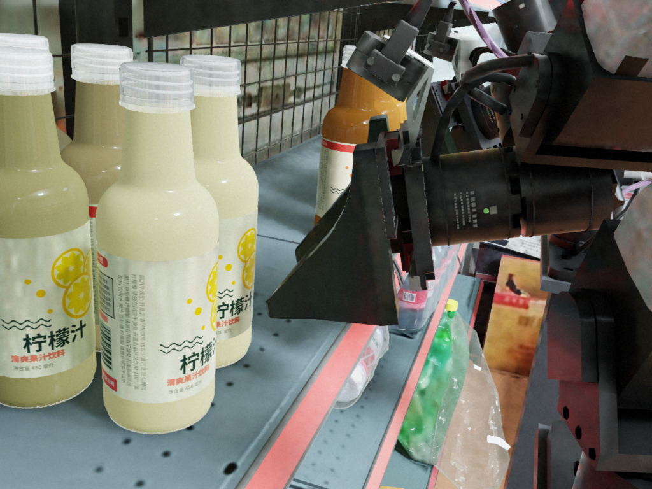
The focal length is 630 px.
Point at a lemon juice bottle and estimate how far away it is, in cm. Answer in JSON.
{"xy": [161, 388], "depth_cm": 34.1}
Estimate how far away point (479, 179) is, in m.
0.367
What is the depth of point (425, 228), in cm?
36.7
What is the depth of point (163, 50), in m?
0.703
